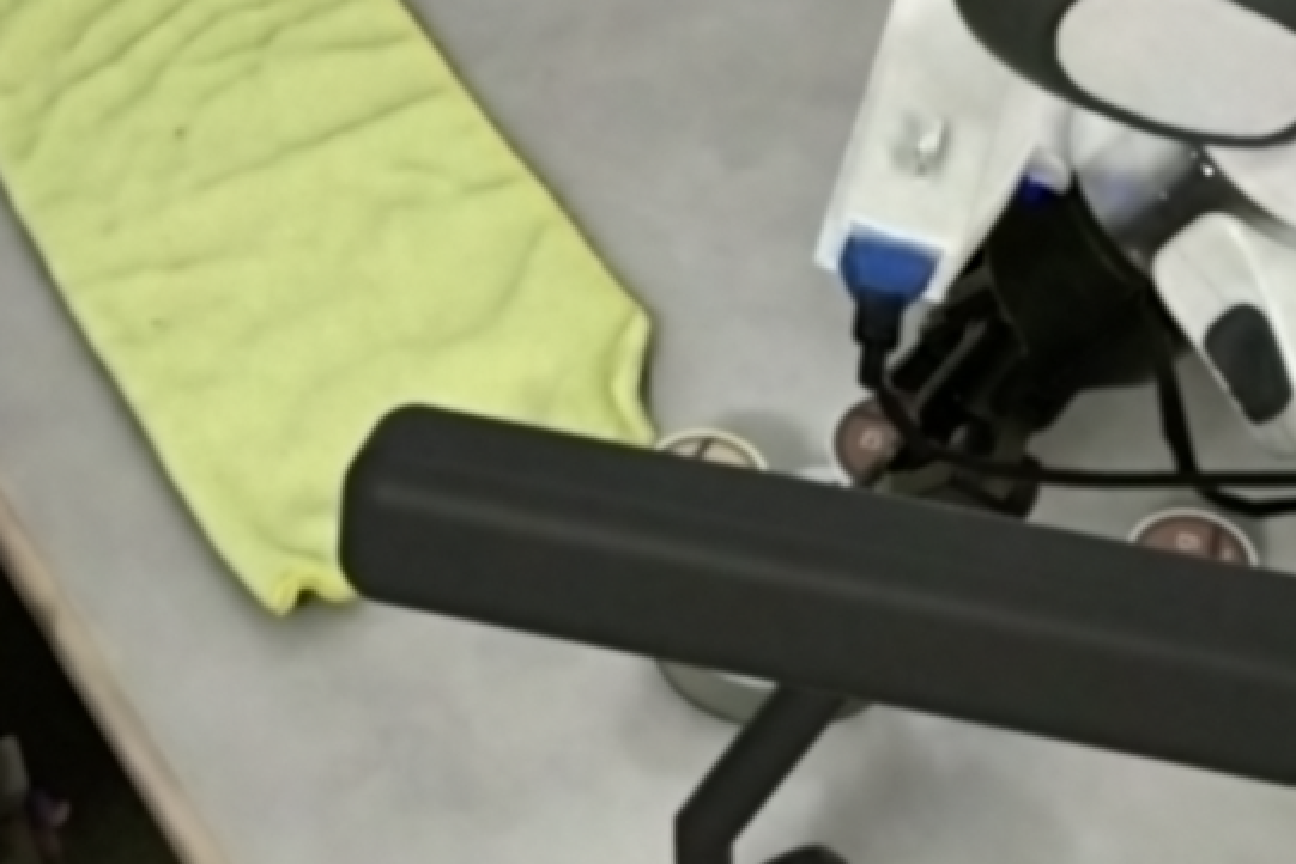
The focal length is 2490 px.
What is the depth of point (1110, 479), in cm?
66.5
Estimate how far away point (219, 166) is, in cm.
107.4
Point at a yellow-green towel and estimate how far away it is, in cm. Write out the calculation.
Position in the image: (264, 192)
Edges: (81, 328), (469, 97)
Size in pixels = √((469 − 81)² + (328 − 97)²) = 452 px
Physical size ≈ 20.0 cm
Depth = focal length × physical size ÷ size in pixels = 2490 × 20.0 ÷ 452 = 110.2 cm
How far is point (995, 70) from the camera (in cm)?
69.0
